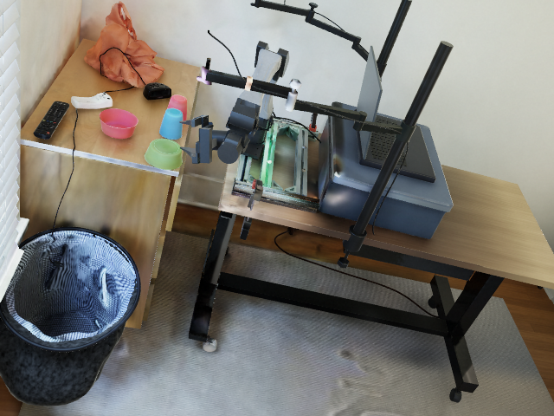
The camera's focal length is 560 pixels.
At what distance from the camera does the black remote at (48, 126) appear? Approx. 1.69 m.
At what distance from the camera does the green bowl at (170, 150) appear? Approx. 1.73 m.
At what distance from the camera does the orange towel at (123, 40) appear? Approx. 2.07 m.
At what distance from the camera does the blue cup at (174, 116) appear? Approx. 1.83 m.
At what distance from the camera does the white remote at (99, 102) appear? Approx. 1.87 m.
